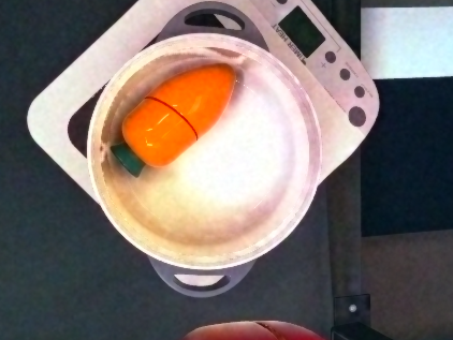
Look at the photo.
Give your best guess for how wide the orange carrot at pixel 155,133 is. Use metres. about 0.040 metres
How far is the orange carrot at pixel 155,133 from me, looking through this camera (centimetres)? about 25.1 centimetres
